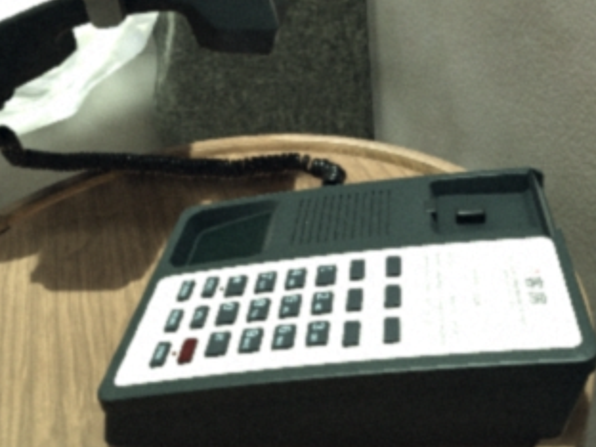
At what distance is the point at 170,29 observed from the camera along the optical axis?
2.597 ft

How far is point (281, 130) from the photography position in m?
0.857

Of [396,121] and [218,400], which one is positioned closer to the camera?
[218,400]

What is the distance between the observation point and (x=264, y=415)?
30.8 centimetres

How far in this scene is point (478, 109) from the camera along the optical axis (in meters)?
0.601

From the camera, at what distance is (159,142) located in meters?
0.861

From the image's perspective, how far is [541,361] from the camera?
0.902ft

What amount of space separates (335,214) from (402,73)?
41.3 cm

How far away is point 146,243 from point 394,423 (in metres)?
0.222

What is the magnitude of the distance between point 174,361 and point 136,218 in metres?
0.184

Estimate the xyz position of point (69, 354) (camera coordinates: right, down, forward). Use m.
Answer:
(-0.116, 0.067, 0.386)

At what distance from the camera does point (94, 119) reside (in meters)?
0.823

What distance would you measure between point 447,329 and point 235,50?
0.741ft

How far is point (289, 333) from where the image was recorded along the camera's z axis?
316 mm

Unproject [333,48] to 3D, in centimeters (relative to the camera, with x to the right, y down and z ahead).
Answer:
(4.1, -20.0, 81.9)

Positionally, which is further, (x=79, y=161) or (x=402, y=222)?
(x=79, y=161)

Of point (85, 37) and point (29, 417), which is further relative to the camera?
point (85, 37)
